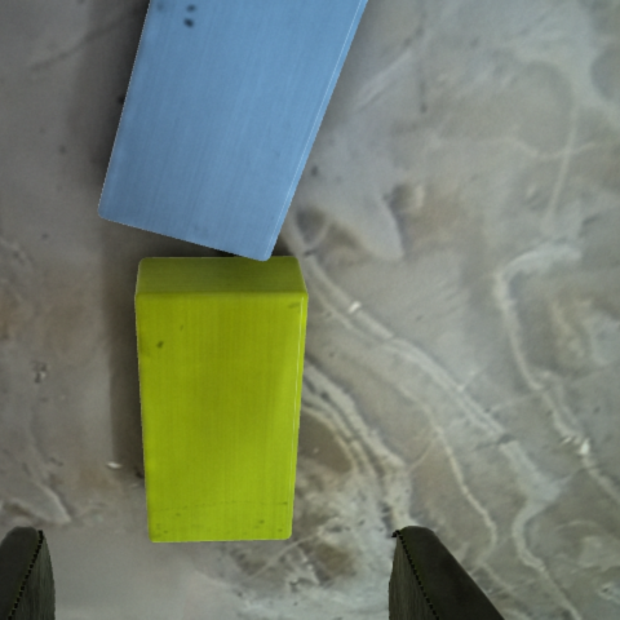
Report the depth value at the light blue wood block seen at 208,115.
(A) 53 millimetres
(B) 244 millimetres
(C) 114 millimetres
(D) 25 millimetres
C
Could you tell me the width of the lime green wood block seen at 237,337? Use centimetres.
2.9 centimetres.
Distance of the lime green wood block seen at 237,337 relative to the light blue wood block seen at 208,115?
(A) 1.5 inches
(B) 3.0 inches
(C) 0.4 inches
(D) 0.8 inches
A
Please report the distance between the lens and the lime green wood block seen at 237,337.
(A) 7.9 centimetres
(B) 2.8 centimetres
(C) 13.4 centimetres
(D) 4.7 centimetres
C
